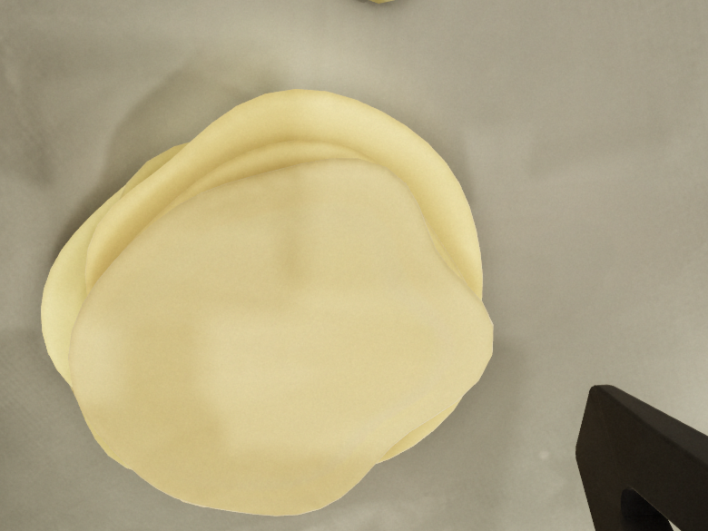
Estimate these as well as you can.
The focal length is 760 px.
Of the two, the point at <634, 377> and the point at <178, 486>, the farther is the point at <634, 377>.
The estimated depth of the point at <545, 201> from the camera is 0.154 m.
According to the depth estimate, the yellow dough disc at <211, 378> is 0.131 m from the camera.
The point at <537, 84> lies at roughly 0.142 m from the camera.
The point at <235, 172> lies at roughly 0.117 m from the camera.
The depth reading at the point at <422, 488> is 0.192 m.
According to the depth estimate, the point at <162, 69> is 0.133 m from the camera.
